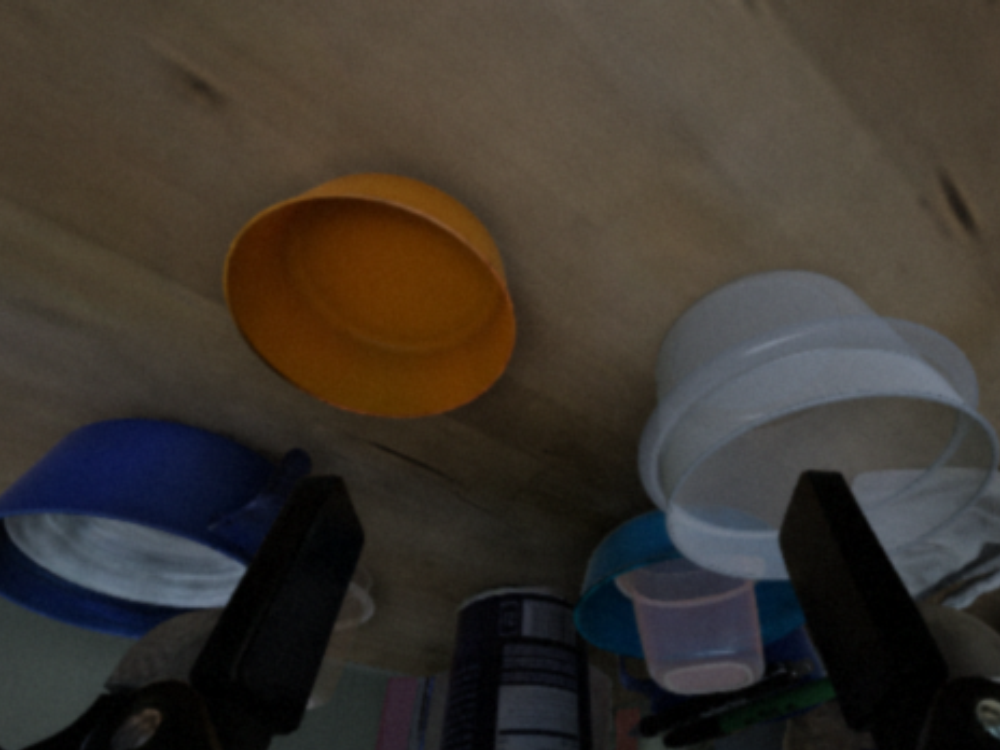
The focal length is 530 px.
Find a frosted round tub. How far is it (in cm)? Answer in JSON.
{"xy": [718, 479], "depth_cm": 19.9}
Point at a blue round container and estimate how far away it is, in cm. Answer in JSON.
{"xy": [139, 455], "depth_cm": 19.3}
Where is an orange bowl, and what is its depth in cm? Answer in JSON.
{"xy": [389, 289], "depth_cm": 17.4}
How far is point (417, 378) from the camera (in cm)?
18.3
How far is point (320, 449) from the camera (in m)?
0.23
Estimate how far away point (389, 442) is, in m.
0.23
